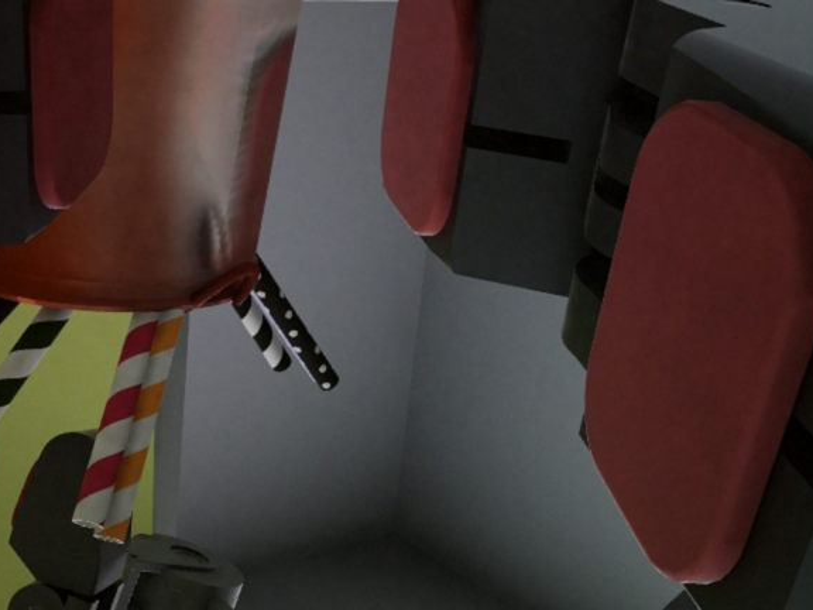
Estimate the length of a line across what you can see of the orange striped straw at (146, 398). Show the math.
Physical size ≈ 7.2 cm
Opposite edges: (108, 540), (171, 309)
Apparent size = √((171 - 108)² + (540 - 309)²) = 239 px
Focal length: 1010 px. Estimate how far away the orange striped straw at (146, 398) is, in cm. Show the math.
Depth = focal length × physical size / apparent size = 1010 × 7.2 / 239 = 30.4 cm
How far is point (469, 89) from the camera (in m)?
0.126
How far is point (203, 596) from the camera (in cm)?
66.2
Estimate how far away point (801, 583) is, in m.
0.065
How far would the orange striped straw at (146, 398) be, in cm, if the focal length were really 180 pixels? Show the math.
Depth = focal length × physical size / apparent size = 180 × 7.2 / 239 = 5.4 cm
